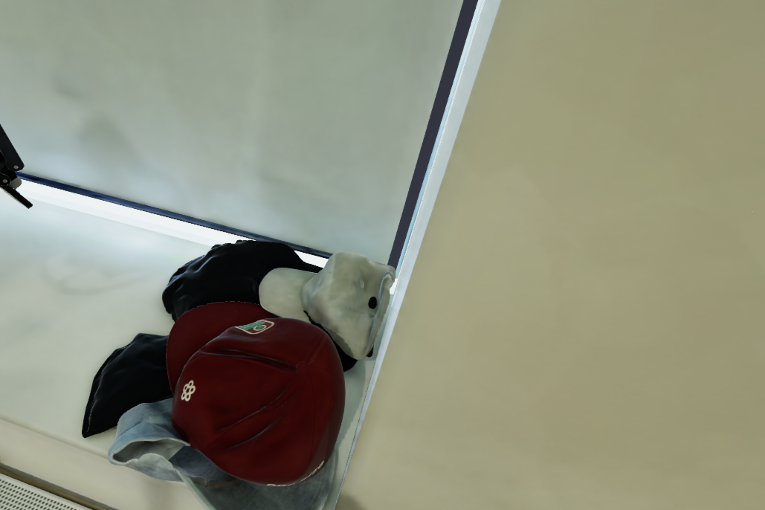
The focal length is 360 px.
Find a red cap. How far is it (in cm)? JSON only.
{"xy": [301, 398], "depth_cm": 36.6}
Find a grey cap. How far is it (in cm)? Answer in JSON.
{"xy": [351, 285], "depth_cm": 56.2}
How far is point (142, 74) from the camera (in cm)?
63.0
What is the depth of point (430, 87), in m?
0.560
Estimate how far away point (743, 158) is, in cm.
16.0
